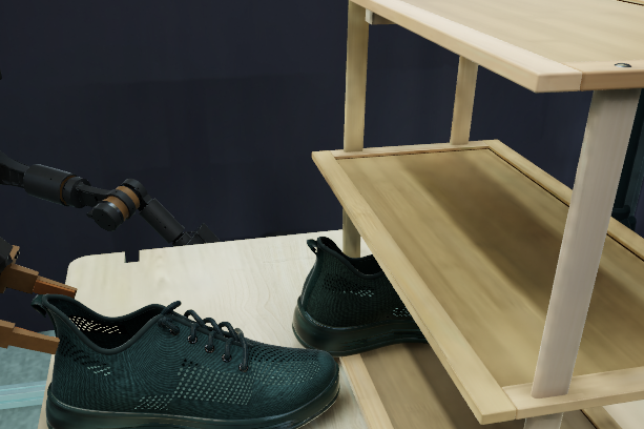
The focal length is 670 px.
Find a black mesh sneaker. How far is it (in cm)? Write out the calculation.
Location: (168, 385)
Endpoints: (52, 370), (339, 370)
Size in the image = 339 - 52 = 287 px
Physical size: about 25.2 cm
Depth = focal length * physical size / size in the image = 670 * 25.2 / 287 = 58.8 cm
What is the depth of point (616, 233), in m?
0.560
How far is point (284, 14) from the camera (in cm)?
189.3
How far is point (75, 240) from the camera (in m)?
2.049
